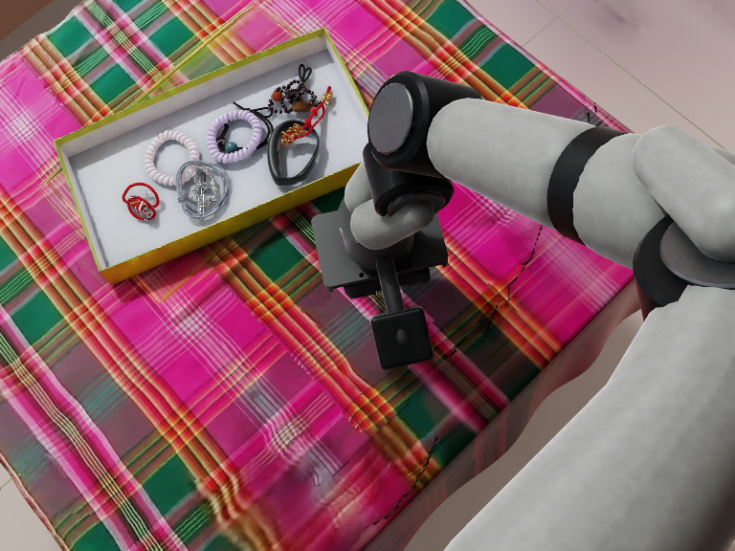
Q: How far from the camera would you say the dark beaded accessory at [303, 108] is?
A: The camera sees the dark beaded accessory at [303, 108] at a depth of 959 millimeters.
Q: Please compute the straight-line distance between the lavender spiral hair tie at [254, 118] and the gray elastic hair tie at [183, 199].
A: The distance of the lavender spiral hair tie at [254, 118] from the gray elastic hair tie at [183, 199] is about 106 millimeters.
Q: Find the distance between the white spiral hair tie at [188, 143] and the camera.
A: The white spiral hair tie at [188, 143] is at a depth of 965 millimeters.
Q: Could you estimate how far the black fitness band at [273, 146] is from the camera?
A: The camera sees the black fitness band at [273, 146] at a depth of 937 millimeters.
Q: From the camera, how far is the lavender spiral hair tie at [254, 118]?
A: The picture puts the lavender spiral hair tie at [254, 118] at a depth of 956 millimeters.
